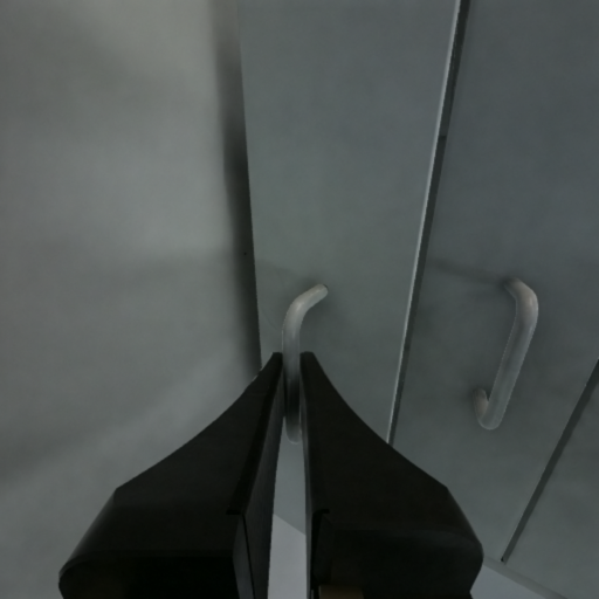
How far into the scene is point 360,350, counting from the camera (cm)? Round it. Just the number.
11
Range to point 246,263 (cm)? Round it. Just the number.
15
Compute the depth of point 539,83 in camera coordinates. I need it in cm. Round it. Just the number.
9
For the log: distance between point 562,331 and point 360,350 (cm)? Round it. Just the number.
9
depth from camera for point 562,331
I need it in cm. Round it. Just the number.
11
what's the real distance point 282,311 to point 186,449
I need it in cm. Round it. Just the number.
8
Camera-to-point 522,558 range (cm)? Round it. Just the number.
15
